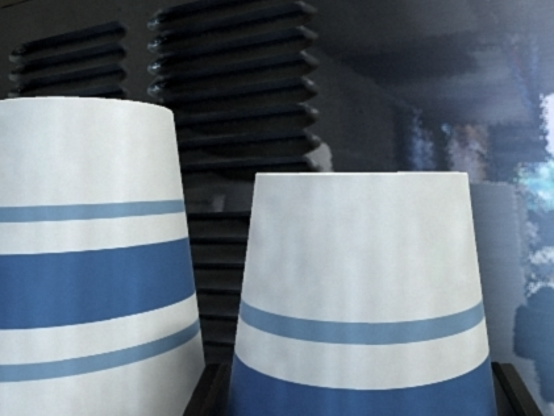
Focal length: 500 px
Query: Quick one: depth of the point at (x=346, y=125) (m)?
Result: About 0.209 metres
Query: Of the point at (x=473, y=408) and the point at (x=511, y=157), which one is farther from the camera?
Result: The point at (x=511, y=157)
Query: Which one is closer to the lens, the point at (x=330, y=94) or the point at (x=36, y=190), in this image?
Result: The point at (x=36, y=190)
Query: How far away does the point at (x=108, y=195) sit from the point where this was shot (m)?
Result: About 0.163 metres
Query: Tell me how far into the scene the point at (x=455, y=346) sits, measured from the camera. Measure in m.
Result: About 0.116 metres
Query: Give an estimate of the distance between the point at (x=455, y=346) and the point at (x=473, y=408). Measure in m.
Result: About 0.015 metres
